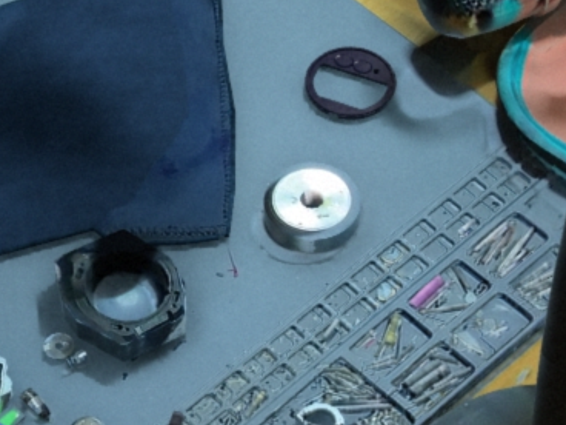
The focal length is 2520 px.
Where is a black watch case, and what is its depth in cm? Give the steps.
Pixel: (116, 305)
Endpoints: (66, 320), (178, 271)
Span in pixels = √((178 - 66)² + (320 - 271)²) = 122 px
Real span ≈ 4.3 cm
Distance = focal length · real span / span in pixels = 2520 · 4.3 / 122 = 88.8 cm
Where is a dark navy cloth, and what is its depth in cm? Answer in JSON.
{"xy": [40, 73], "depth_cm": 95.2}
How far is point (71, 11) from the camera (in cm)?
97.0
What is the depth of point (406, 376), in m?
0.868
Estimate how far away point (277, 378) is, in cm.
87.2
